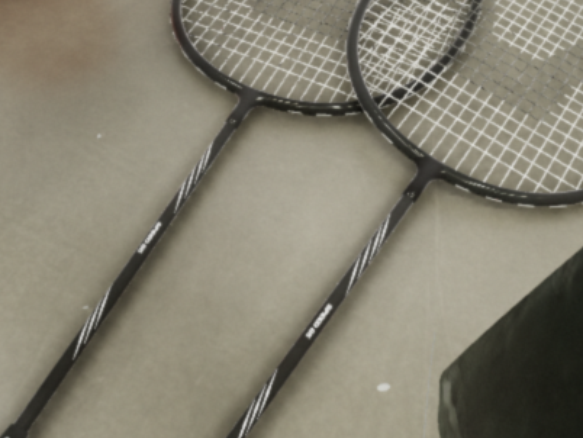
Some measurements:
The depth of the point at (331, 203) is 13 in.
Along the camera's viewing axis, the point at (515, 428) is 3 in out.
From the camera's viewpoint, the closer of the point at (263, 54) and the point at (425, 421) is the point at (425, 421).
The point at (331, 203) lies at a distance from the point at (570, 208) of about 5 in.
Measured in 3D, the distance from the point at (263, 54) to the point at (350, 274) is 7 in.
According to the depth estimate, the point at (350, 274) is 11 in from the camera.
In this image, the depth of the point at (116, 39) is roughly 15 in.
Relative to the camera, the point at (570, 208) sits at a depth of 13 in.
